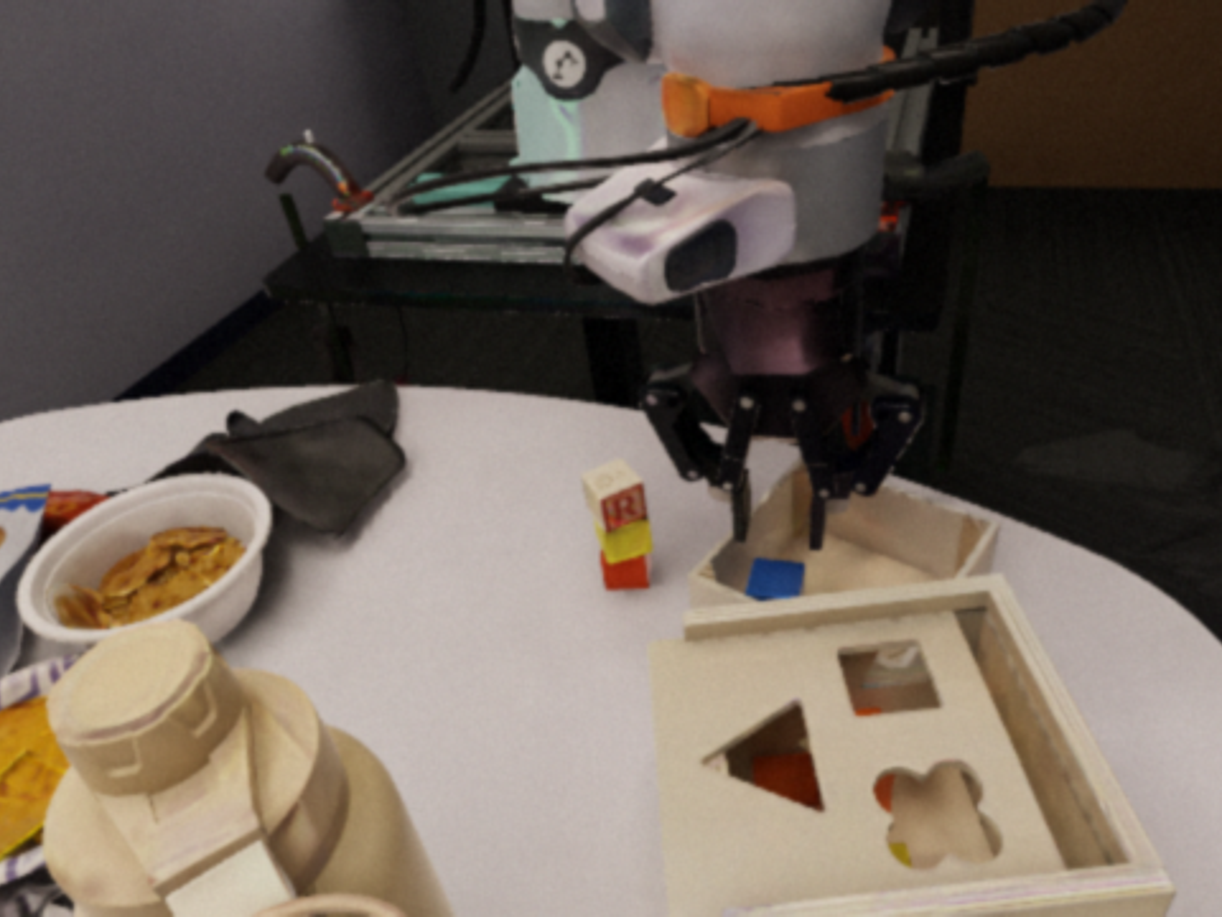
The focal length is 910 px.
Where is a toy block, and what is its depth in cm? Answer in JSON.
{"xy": [619, 490], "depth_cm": 54.7}
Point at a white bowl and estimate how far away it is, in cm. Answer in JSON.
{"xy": [115, 518], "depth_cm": 63.4}
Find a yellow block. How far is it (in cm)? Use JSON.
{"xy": [640, 538], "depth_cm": 57.3}
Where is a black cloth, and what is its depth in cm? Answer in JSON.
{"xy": [309, 444], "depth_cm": 68.7}
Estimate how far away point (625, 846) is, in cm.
45.8
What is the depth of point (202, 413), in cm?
83.3
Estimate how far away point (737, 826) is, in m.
0.321
